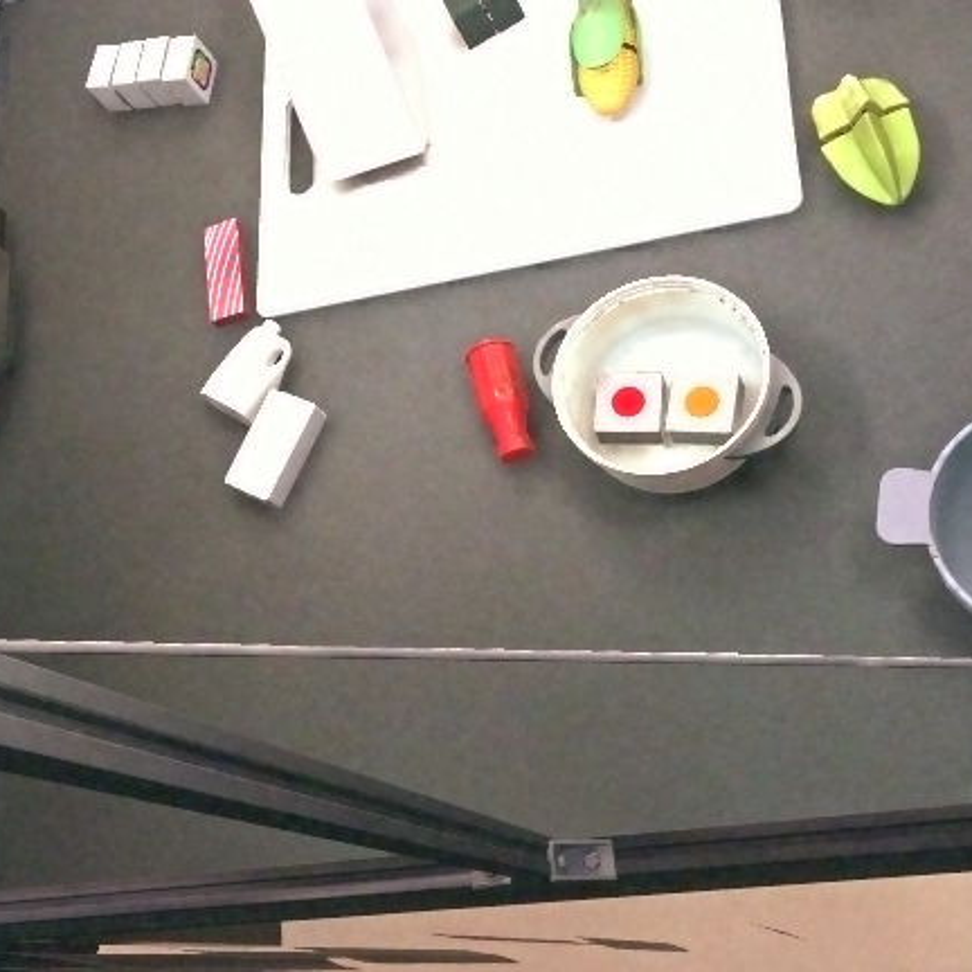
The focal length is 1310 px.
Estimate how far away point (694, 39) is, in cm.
82.3
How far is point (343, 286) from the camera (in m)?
0.877
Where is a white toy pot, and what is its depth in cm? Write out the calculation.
Location: (633, 329)
Endpoints: (571, 440), (762, 330)
Size in the image = √((762 − 571)² + (440 − 330)²) = 220 px
Real size ≈ 11.6 cm
Distance from the camera = focal length × real size ÷ size in the image = 1310 × 11.6 ÷ 220 = 69.1 cm
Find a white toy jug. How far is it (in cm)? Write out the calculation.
Location: (230, 385)
Endpoints: (224, 411), (281, 330)
Size in the image = √((281 − 224)² + (411 − 330)²) = 99 px
Real size ≈ 6.8 cm
Distance from the camera = focal length × real size ÷ size in the image = 1310 × 6.8 ÷ 99 = 90.0 cm
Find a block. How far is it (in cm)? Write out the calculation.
Location: (714, 401)
Endpoints: (668, 408), (742, 408)
Size in the image = 742 − 668 = 74 px
Real size ≈ 4.0 cm
Distance from the camera = focal length × real size ÷ size in the image = 1310 × 4.0 ÷ 74 = 70.8 cm
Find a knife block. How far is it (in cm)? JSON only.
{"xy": [361, 124], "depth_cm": 85.1}
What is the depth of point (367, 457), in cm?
83.4
